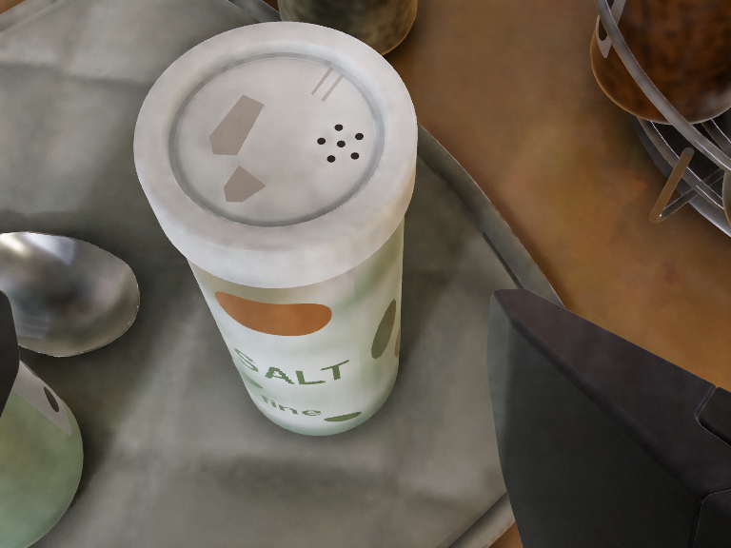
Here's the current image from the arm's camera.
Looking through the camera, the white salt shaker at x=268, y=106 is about 12 cm away.
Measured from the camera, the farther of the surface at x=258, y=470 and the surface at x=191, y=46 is the surface at x=191, y=46.
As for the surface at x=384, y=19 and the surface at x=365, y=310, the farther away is the surface at x=384, y=19.
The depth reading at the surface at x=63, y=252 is 21 cm.
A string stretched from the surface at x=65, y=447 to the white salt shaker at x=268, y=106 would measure 10 cm.
